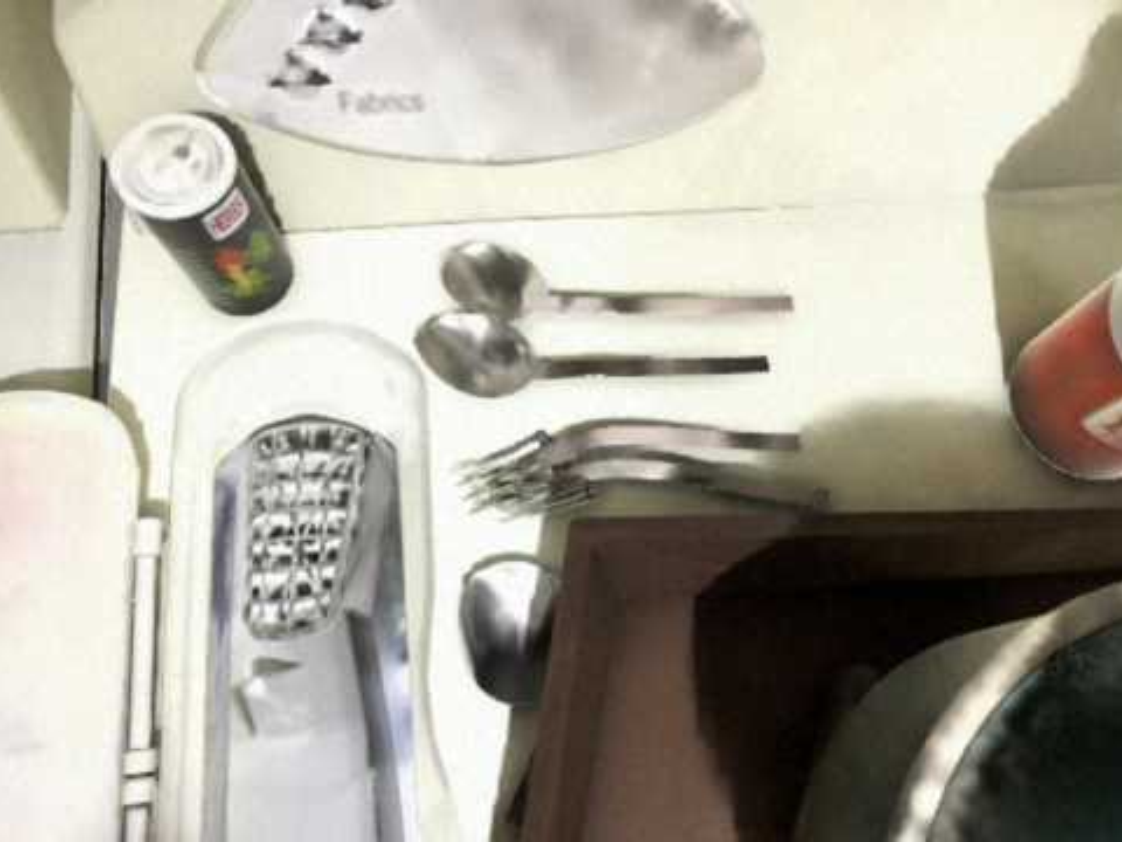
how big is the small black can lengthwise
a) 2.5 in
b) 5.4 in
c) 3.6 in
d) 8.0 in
c) 3.6 in
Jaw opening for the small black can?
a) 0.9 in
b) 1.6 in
b) 1.6 in
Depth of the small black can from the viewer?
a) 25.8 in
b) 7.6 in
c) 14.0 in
c) 14.0 in
